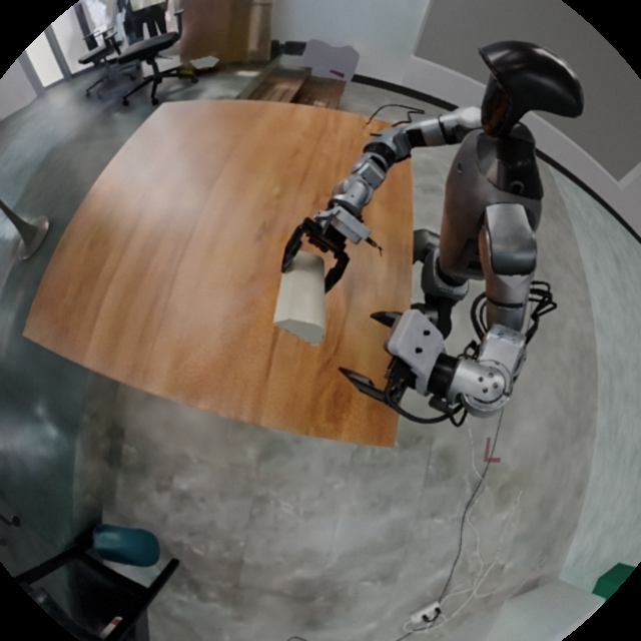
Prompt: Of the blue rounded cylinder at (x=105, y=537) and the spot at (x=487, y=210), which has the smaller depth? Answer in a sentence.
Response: Looking at the blue rounded cylinder at (x=105, y=537) and the spot at (x=487, y=210), the camera sits closer to the spot at (x=487, y=210).

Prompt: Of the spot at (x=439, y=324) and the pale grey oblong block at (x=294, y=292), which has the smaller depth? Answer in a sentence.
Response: Looking at the spot at (x=439, y=324) and the pale grey oblong block at (x=294, y=292), the camera sits closer to the pale grey oblong block at (x=294, y=292).

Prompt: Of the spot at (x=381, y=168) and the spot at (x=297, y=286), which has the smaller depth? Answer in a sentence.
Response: Looking at the spot at (x=381, y=168) and the spot at (x=297, y=286), the camera sits closer to the spot at (x=297, y=286).

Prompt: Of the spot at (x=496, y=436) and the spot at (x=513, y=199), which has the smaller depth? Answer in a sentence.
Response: Looking at the spot at (x=496, y=436) and the spot at (x=513, y=199), the camera sits closer to the spot at (x=513, y=199).

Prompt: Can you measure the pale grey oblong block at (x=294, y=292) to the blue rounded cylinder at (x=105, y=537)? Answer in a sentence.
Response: Measured in 3D, the distance from the pale grey oblong block at (x=294, y=292) to the blue rounded cylinder at (x=105, y=537) is 1519 mm.

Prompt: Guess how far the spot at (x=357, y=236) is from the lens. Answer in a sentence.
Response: The estimated depth of the spot at (x=357, y=236) from the camera is 362 mm.

